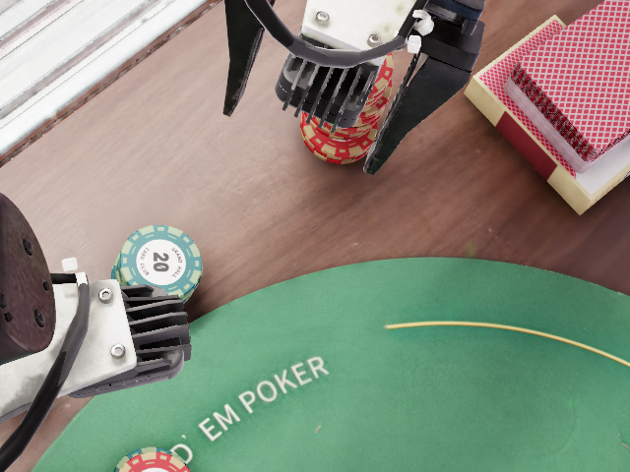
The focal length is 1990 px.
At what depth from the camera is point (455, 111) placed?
1059 millimetres

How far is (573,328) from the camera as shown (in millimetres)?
1015

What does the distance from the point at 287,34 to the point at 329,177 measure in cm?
29.6

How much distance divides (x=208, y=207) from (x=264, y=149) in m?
0.046

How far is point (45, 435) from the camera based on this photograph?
94.2 cm

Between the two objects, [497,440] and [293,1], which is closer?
[497,440]

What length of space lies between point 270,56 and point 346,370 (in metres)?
0.180

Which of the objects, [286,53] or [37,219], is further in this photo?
[286,53]

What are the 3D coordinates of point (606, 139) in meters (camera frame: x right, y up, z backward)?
(0.148, 0.049, -1.013)

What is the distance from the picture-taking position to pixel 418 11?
80.8cm

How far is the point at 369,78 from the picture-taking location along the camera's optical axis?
0.797m

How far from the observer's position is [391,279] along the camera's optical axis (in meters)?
1.007

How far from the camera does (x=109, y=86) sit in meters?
1.027

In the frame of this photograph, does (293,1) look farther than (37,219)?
Yes

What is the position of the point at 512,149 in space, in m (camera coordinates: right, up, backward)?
(0.105, 0.046, -1.055)

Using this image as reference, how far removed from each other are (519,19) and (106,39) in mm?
227

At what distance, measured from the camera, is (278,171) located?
1.024 m

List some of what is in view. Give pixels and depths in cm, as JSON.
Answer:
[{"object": "card box", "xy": [579, 197], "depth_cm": 103.6}, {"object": "red poker chip", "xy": [314, 136], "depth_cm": 102.3}, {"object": "red backed playing cards", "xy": [581, 166], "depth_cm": 102.8}]
